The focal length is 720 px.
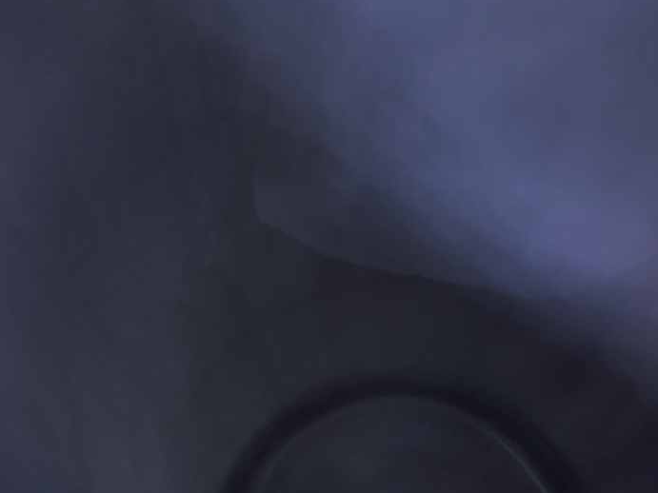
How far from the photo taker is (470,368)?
5.26 inches

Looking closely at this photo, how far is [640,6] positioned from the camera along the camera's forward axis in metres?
0.07

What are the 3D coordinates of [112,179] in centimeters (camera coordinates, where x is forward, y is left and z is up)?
(7.1, 2.1, 0.7)

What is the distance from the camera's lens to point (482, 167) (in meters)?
0.10

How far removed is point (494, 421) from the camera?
0.14 metres

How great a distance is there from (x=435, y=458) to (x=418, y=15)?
82 millimetres

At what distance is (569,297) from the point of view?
0.11m

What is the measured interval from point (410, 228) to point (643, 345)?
3.7cm

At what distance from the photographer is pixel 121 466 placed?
78 mm

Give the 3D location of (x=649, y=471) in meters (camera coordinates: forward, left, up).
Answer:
(0.104, -0.046, -0.032)

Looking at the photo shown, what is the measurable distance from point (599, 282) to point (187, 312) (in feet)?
0.19

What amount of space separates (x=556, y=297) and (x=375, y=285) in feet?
0.10

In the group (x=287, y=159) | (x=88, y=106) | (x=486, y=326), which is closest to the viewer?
(x=88, y=106)

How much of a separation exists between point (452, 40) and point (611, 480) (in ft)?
0.24

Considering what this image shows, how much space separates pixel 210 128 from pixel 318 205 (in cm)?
2.5

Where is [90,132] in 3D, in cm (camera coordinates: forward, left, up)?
(6.6, 2.2, 1.0)

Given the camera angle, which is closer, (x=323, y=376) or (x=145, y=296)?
(x=145, y=296)

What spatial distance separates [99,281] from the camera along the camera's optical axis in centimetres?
7.2

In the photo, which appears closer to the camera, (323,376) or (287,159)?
(287,159)

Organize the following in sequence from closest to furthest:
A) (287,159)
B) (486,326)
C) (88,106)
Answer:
1. (88,106)
2. (287,159)
3. (486,326)

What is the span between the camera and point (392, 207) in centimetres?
10.7

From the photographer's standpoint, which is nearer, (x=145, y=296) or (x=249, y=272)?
(x=145, y=296)

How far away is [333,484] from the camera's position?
0.13 meters
